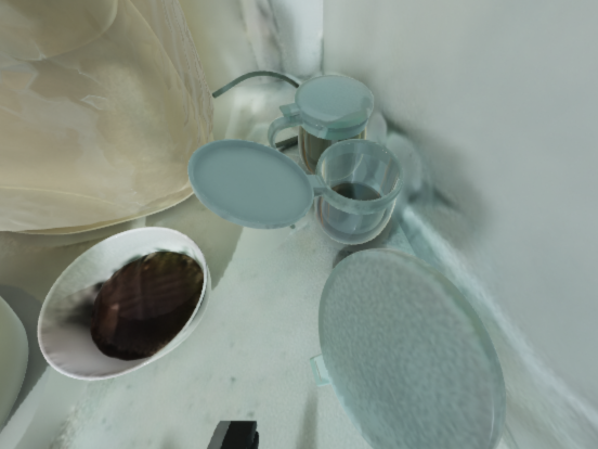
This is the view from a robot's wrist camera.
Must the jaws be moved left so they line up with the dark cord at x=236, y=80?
yes

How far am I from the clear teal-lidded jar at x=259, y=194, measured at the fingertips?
approx. 5.6 in

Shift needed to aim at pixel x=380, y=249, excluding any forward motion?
0.6 in to the right and 2.9 in up

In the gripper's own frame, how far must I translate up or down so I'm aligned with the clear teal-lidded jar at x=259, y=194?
3.3 in up

